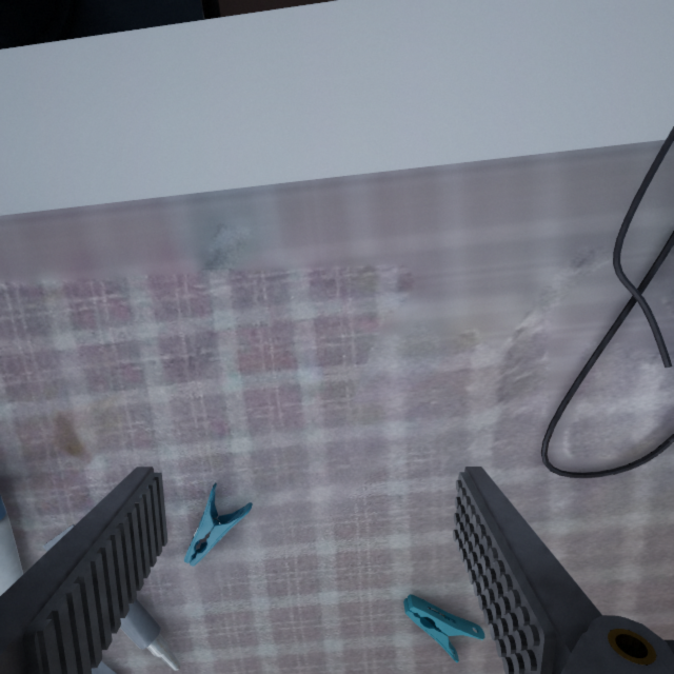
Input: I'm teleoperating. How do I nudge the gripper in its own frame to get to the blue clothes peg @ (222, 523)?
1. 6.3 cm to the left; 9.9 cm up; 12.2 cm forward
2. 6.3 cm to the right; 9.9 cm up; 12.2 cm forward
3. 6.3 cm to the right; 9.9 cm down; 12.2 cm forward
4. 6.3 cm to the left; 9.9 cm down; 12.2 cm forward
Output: 4
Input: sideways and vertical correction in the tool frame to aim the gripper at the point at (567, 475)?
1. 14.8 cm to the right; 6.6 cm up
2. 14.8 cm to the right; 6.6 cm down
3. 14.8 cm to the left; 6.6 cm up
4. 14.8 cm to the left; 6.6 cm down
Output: 2
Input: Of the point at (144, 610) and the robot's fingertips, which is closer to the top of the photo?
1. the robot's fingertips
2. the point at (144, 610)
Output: 1
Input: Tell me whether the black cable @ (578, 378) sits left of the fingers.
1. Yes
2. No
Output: 2
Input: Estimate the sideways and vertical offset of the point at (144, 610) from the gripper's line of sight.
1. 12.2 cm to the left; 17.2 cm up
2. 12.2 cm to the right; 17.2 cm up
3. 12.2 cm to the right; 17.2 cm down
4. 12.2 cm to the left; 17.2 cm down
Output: 4
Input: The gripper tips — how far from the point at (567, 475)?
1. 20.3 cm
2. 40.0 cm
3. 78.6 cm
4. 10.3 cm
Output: 1
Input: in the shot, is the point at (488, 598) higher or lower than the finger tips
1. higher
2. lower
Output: 2
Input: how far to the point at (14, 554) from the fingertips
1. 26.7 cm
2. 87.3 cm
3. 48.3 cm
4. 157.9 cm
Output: 1
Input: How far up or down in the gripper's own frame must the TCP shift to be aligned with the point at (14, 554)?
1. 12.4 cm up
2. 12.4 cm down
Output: 2
